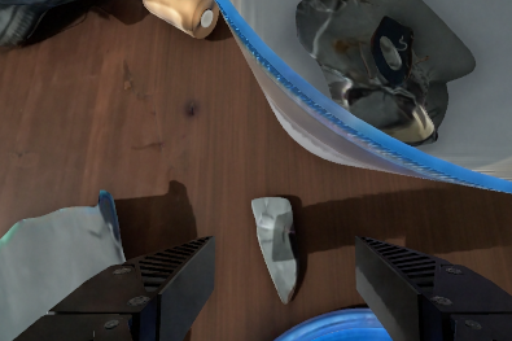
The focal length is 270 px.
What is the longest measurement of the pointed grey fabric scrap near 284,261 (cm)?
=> Best guess, 6.4 cm.
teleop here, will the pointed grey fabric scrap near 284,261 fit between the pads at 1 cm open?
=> No
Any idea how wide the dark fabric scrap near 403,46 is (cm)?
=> Just about 2.6 cm.
